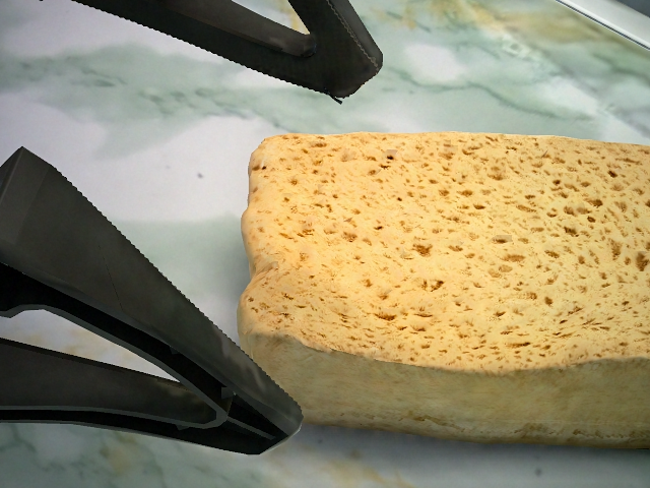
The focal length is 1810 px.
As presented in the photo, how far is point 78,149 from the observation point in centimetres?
48.2

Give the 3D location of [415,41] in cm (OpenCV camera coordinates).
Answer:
(2.5, -5.6, 50.2)

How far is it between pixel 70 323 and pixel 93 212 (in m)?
0.165

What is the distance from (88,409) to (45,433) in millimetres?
113

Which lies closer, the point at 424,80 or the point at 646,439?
the point at 646,439

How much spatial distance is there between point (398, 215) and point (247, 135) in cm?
7.3

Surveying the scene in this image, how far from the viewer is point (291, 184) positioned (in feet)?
1.407

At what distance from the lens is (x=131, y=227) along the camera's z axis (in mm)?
464

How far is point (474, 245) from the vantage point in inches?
16.41

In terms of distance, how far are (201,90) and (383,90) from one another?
0.049 m

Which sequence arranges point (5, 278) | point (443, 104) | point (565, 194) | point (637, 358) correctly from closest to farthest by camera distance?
point (5, 278)
point (637, 358)
point (565, 194)
point (443, 104)

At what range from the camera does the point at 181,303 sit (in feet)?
0.981

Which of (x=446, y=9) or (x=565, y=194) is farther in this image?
(x=446, y=9)

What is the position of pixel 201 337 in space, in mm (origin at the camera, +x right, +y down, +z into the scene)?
(-21, 15, 302)

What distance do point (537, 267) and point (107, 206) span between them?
120mm

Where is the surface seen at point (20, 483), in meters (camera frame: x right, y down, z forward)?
(-0.070, 0.055, 0.418)

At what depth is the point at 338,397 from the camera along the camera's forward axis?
1.353 ft

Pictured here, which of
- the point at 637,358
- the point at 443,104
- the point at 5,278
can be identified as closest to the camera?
the point at 5,278

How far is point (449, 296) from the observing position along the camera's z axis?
0.407 m

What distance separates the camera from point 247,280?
45.2cm

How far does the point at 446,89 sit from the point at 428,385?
0.115 metres

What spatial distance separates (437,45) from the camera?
50.0 centimetres
